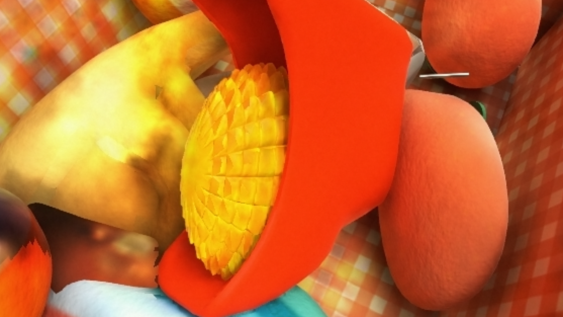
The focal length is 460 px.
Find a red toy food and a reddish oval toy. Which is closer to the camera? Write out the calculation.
Red toy food: at (290, 25), depth: about 9.0 cm
Reddish oval toy: at (451, 204), depth: about 12.2 cm
Comparison: 9.0 < 12.2
Closer: red toy food
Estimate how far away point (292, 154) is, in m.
0.10
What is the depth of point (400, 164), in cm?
13.5
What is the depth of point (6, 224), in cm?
9.0
